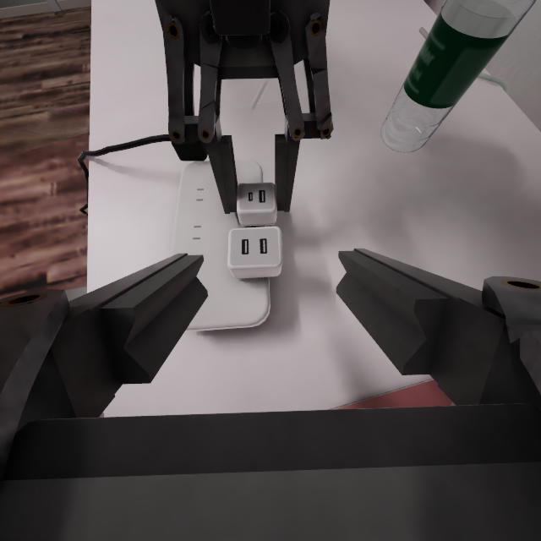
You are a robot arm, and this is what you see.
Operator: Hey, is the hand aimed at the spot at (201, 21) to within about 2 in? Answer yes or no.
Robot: no
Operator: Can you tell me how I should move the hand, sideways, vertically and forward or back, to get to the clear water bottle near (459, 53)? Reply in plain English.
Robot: 6 in to the right, 6 in up and 5 in forward from the fingertips.
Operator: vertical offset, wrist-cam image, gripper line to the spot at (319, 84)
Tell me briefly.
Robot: Offset is 4 in up.
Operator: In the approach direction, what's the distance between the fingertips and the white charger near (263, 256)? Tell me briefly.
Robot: Around 2 in to go.
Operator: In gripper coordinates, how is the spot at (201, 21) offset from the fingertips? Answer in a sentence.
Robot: Move 1 in to the left, 5 in up and 1 in forward.
